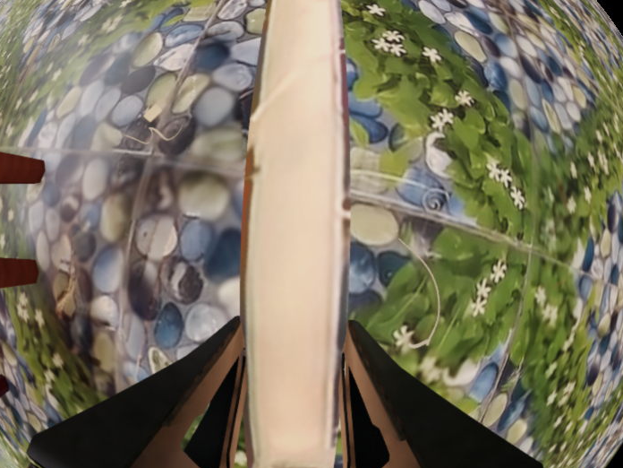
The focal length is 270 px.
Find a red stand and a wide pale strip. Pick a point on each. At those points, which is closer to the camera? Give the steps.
Red stand: at (30, 170), depth ≈ 19.5 cm
Wide pale strip: at (303, 202), depth ≈ 8.9 cm
Comparison: 8.9 < 19.5
Answer: wide pale strip
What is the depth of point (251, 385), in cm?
8.8
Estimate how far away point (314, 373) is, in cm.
8.7
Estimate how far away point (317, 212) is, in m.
0.089
